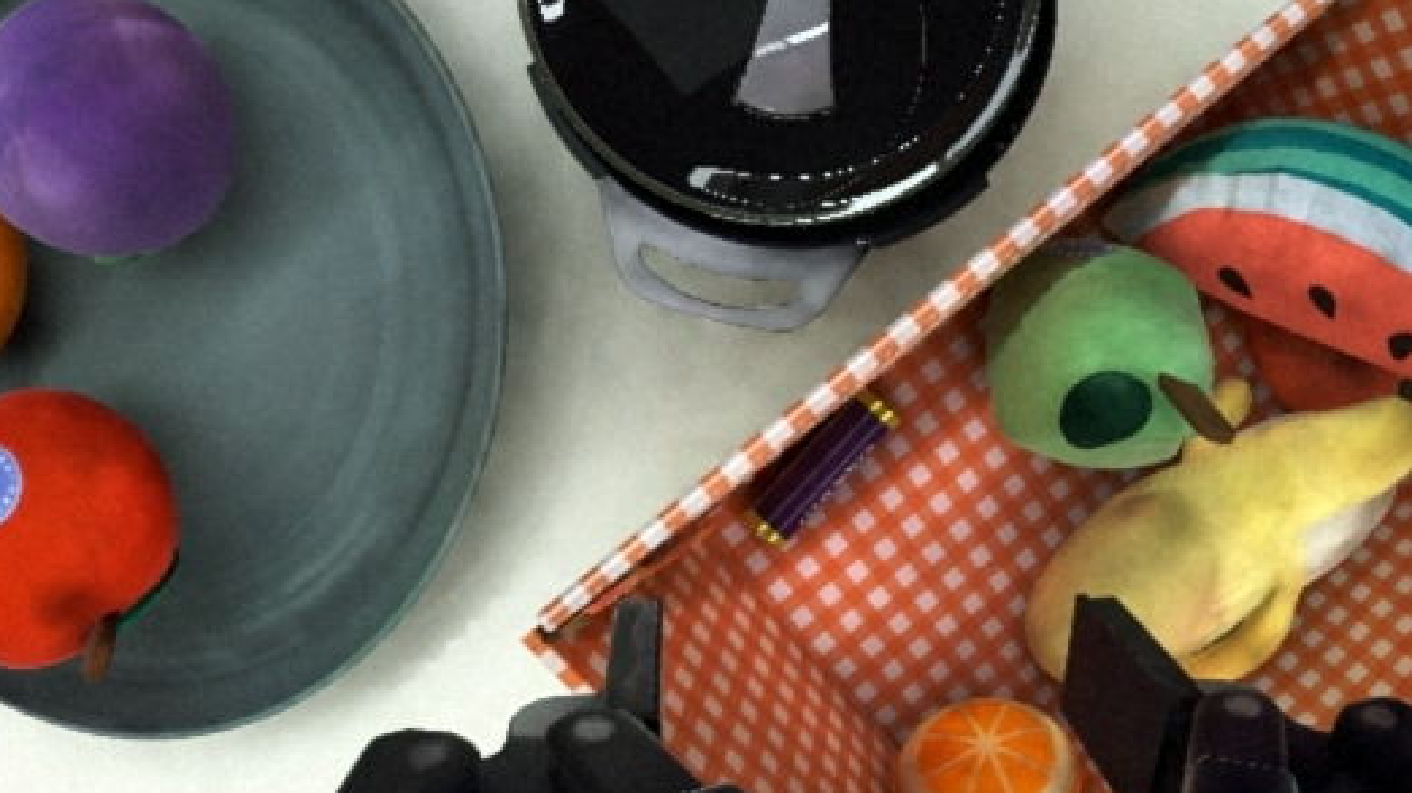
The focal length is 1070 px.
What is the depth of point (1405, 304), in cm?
22.2
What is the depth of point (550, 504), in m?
0.310
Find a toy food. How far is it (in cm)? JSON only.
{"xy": [1343, 261], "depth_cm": 22.6}
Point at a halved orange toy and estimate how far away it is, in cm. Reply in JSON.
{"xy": [1015, 780], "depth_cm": 27.6}
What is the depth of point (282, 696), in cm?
28.1
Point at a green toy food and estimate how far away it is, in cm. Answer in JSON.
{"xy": [1115, 374], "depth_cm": 22.4}
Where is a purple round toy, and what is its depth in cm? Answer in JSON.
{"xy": [101, 82], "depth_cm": 19.8}
